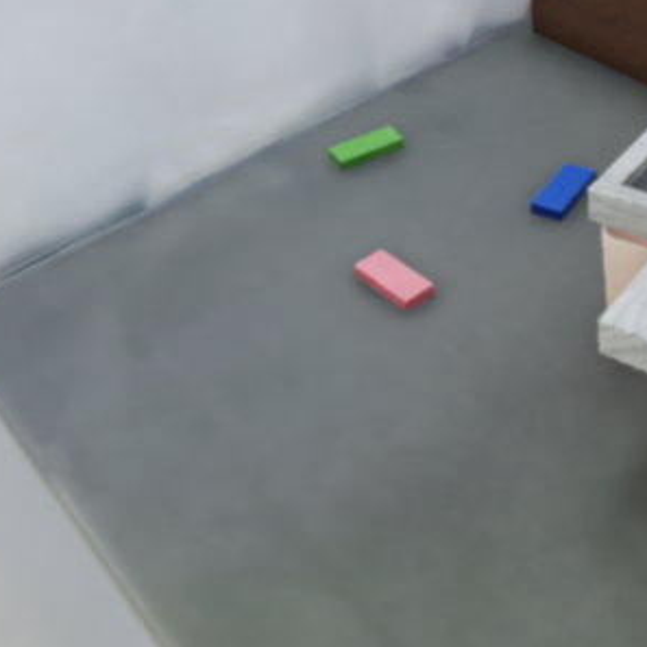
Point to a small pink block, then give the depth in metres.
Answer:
(380, 269), 0.572 metres

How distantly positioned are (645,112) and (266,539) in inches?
14.25

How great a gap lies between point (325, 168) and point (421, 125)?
2.80 inches

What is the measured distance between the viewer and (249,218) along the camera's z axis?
0.638m

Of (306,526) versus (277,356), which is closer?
(306,526)

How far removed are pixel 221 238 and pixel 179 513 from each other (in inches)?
7.57

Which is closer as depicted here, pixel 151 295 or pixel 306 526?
pixel 306 526

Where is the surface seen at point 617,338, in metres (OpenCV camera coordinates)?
(0.109, 0.006, 0.404)

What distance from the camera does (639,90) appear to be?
26.50 inches

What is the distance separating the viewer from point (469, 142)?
2.166ft

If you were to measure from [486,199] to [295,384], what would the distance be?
0.167m

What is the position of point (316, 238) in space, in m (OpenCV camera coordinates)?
(-0.004, -0.048, 0.613)

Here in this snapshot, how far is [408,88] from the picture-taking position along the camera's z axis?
721 mm

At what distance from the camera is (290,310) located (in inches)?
22.49

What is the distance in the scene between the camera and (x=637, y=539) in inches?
17.12

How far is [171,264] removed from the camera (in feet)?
2.026

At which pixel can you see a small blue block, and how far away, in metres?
(578, 179), 0.601 metres

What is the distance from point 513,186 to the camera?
61.9 centimetres
